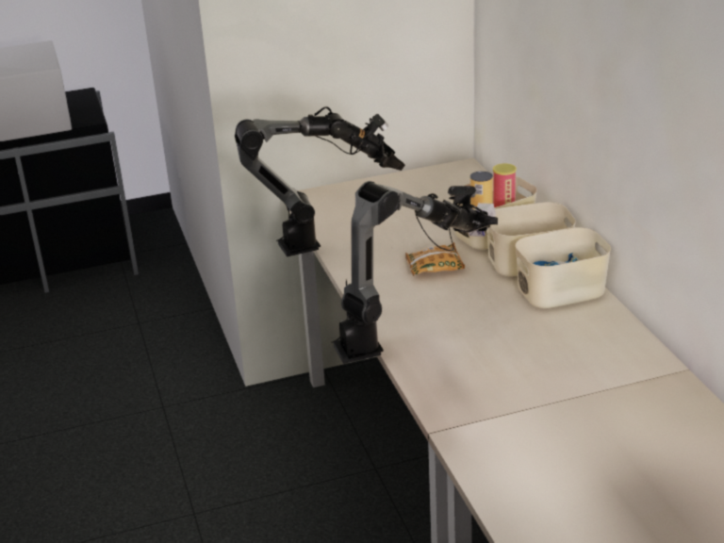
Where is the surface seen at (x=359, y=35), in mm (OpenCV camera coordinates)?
(-8, -753, 3687)

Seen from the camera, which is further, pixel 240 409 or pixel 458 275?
pixel 240 409

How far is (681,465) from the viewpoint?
8.429 ft

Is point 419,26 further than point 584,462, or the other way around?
point 419,26

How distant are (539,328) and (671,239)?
0.438 metres

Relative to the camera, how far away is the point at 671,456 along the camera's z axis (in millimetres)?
2596

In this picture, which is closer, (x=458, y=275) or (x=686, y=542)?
(x=686, y=542)

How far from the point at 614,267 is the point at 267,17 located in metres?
1.311

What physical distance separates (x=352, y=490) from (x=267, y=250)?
871 millimetres

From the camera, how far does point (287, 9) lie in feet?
11.721

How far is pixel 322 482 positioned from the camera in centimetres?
372.9

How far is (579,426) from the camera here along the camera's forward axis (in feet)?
8.883

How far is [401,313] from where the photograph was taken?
10.431ft

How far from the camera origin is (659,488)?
2506 millimetres

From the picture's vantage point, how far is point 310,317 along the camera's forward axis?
4038mm

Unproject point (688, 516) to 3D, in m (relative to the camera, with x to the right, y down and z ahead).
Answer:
(0.686, 0.513, 2.427)

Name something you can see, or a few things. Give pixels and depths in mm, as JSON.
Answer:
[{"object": "orange snack bag", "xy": [446, 262], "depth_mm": 3341}, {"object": "cream bin", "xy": [562, 287], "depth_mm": 3125}]

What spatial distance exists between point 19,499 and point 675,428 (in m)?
2.147
